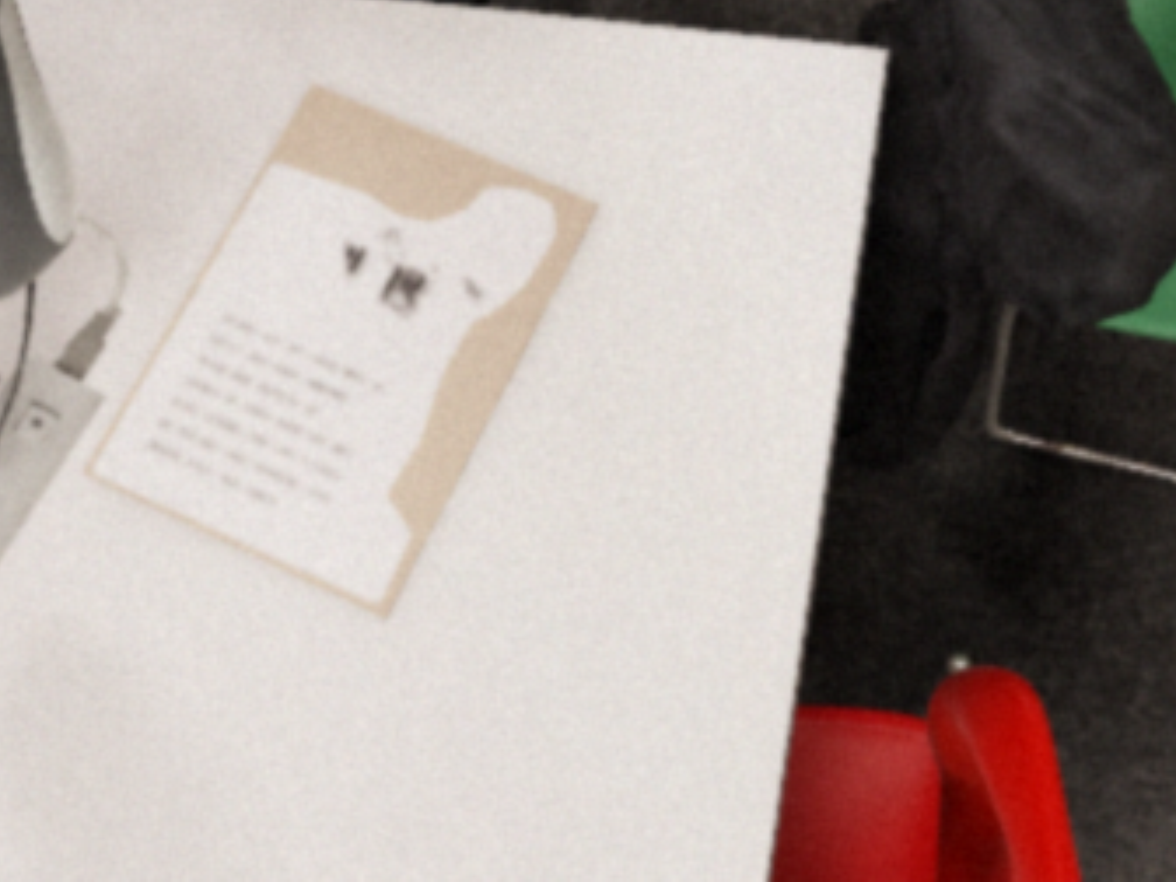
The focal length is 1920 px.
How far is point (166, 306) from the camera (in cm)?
123.5
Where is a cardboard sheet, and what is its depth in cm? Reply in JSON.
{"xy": [414, 292], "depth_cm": 122.8}
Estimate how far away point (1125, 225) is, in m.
1.219
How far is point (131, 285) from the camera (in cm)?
124.1
